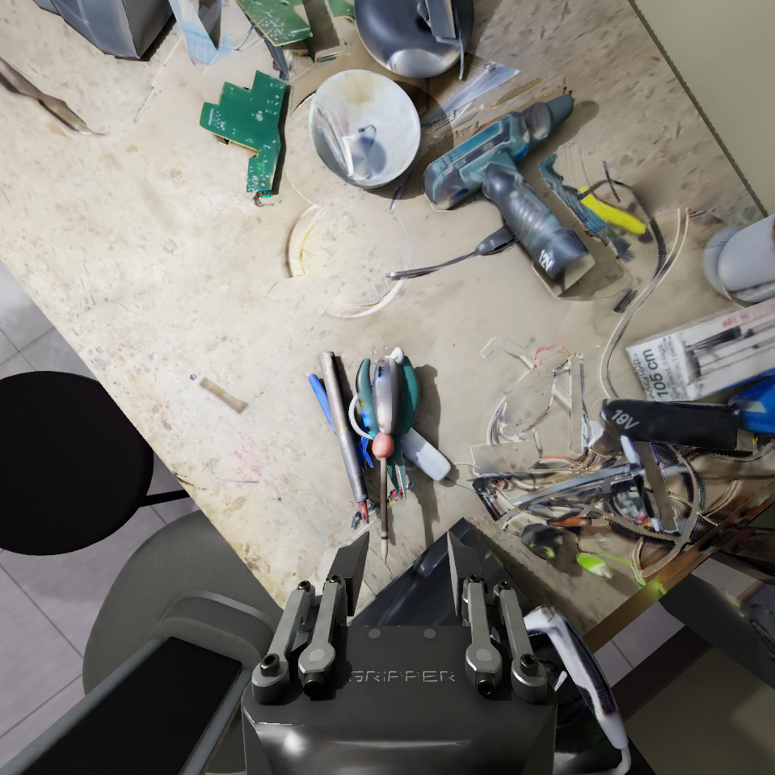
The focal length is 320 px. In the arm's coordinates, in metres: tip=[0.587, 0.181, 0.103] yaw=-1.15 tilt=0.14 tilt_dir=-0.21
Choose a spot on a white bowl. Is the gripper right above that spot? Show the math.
White bowl: at (347, 105)
Where the gripper would land: (398, 479)
Error right in the image: about -0.058 m
Error up in the image: about 0.415 m
Image right, in the arm's axes = (cos(yaw), sin(yaw)) = (cos(-1.15), sin(-1.15)) = (0.408, -0.913)
Image up, in the arm's axes = (-sin(yaw), cos(yaw)) = (0.913, 0.408)
Move = error right * image right + error up * image up = -0.058 * (0.408, -0.913) + 0.415 * (0.913, 0.408) = (0.355, 0.222) m
New position = tip + move = (0.587, 0.181) + (0.355, 0.222) = (0.942, 0.403) m
Distance to move = sqrt(0.355^2 + 0.222^2) = 0.419 m
Lined up (within 0.02 m)? 0.419 >= 0.02, so no
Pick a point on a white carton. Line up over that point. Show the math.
White carton: at (667, 372)
Where the gripper would land: (398, 479)
Error right in the image: about 0.300 m
Error up in the image: about 0.127 m
Image right, in the arm's axes = (cos(yaw), sin(yaw)) = (cos(-1.15), sin(-1.15)) = (0.408, -0.913)
Image up, in the arm's axes = (-sin(yaw), cos(yaw)) = (0.913, 0.408)
Move = error right * image right + error up * image up = 0.300 * (0.408, -0.913) + 0.127 * (0.913, 0.408) = (0.238, -0.222) m
New position = tip + move = (0.587, 0.181) + (0.238, -0.222) = (0.825, -0.041) m
Distance to move = sqrt(0.238^2 + (-0.222)^2) = 0.325 m
Lined up to begin with (within 0.02 m)? 0.325 >= 0.02, so no
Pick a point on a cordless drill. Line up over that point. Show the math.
Cordless drill: at (562, 251)
Where the gripper would land: (398, 479)
Error right in the image: about 0.176 m
Error up in the image: about 0.256 m
Image right, in the arm's axes = (cos(yaw), sin(yaw)) = (cos(-1.15), sin(-1.15)) = (0.408, -0.913)
Image up, in the arm's axes = (-sin(yaw), cos(yaw)) = (0.913, 0.408)
Move = error right * image right + error up * image up = 0.176 * (0.408, -0.913) + 0.256 * (0.913, 0.408) = (0.306, -0.056) m
New position = tip + move = (0.587, 0.181) + (0.306, -0.056) = (0.893, 0.125) m
Distance to move = sqrt(0.306^2 + (-0.056)^2) = 0.311 m
Lined up to begin with (within 0.02 m)? 0.311 >= 0.02, so no
